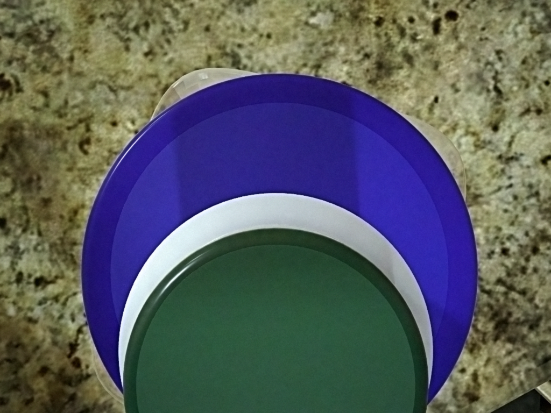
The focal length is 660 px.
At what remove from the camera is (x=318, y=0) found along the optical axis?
36.7 centimetres

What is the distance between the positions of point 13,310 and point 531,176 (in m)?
0.291

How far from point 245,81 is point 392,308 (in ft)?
0.397

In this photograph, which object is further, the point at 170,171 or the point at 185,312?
the point at 170,171

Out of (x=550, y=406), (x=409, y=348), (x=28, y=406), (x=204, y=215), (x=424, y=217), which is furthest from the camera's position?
(x=550, y=406)

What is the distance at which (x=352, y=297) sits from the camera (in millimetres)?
81

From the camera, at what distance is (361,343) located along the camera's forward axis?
0.081 m

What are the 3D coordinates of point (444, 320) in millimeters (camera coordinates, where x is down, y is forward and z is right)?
(32, 187, 48)

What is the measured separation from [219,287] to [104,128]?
300 millimetres

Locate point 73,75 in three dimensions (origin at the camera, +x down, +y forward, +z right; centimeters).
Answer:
(-7.2, 36.5, -11.1)

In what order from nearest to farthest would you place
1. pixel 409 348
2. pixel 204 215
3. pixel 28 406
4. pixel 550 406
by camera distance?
pixel 409 348 < pixel 204 215 < pixel 28 406 < pixel 550 406

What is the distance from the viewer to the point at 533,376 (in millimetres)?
358

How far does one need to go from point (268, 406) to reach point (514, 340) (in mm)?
310

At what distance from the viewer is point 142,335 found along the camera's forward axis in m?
0.081

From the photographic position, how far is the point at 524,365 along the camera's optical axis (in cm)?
35.7

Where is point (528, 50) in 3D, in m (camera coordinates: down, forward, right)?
(-0.086, 0.365, 0.139)

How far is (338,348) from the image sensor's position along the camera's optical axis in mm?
81

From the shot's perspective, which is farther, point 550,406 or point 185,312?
point 550,406

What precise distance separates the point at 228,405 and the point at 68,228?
300mm

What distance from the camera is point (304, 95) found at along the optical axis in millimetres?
189

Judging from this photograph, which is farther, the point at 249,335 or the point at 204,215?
the point at 204,215

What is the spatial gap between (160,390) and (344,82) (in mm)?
302

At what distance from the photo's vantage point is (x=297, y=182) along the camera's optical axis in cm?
18.8
